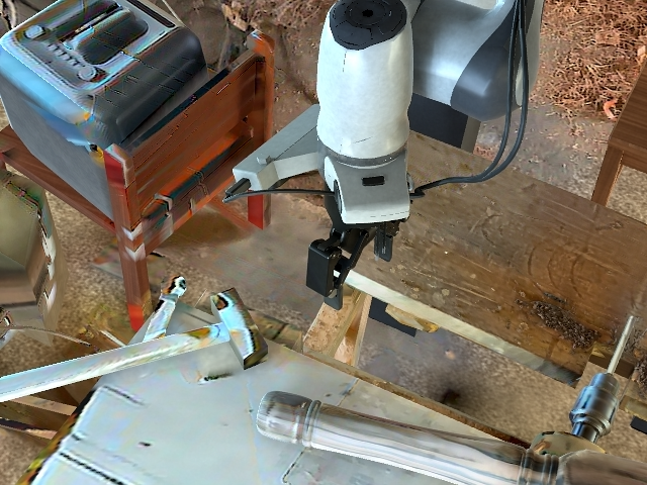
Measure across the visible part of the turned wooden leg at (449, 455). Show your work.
Real span ≈ 5.4 cm
Opposite edges: (445, 480), (454, 433)
Apparent span = sqrt((454 - 445)^2 + (480 - 433)^2) = 48 px
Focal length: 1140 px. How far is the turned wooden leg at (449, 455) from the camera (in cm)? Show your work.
Depth = focal length * real span / apparent span = 1140 * 5.4 / 48 = 128.2 cm
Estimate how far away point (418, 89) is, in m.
1.083
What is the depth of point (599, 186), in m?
2.285
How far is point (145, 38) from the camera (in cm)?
206.3
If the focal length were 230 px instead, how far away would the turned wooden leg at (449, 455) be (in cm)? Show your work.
Depth = focal length * real span / apparent span = 230 * 5.4 / 48 = 25.9 cm
